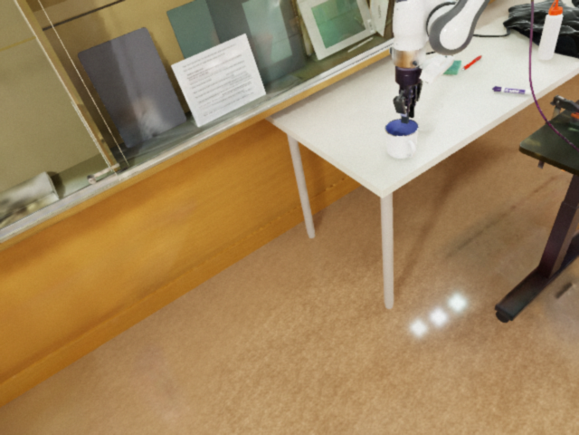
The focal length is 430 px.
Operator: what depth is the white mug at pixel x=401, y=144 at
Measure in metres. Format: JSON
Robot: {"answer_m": 1.28}
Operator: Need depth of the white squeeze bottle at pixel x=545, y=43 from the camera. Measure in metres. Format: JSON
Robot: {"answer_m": 1.56}
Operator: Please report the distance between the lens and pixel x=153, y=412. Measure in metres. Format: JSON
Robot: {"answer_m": 1.70}
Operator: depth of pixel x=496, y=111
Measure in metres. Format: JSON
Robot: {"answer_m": 1.42}
